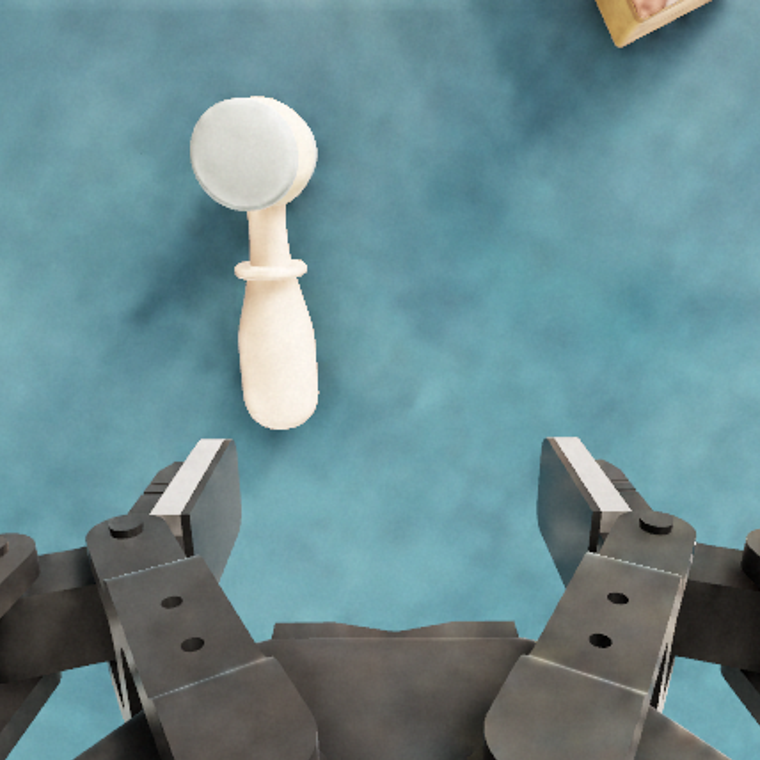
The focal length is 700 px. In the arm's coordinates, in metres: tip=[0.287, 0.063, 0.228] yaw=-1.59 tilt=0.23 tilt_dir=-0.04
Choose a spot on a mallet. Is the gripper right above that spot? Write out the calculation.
Mallet: pixel (238, 167)
Going straight down, the gripper lands at: (384, 409)
Error right in the image ≈ -0.046 m
Error up in the image ≈ 0.082 m
Image right, in the arm's axes = (cos(yaw), sin(yaw)) = (cos(-1.59), sin(-1.59)) = (-0.019, -1.000)
Image up, in the arm's axes = (-sin(yaw), cos(yaw)) = (1.000, -0.019)
Move = error right × image right + error up × image up = -0.046 × (-0.019, -1.000) + 0.082 × (1.000, -0.019) = (0.083, 0.044) m
New position = tip + move = (0.287, 0.063) + (0.083, 0.044) = (0.370, 0.107) m
Distance to move = √(0.083² + 0.044²) = 0.094 m
Lined up (within 0.02 m)? 0.094 ≥ 0.02, so no
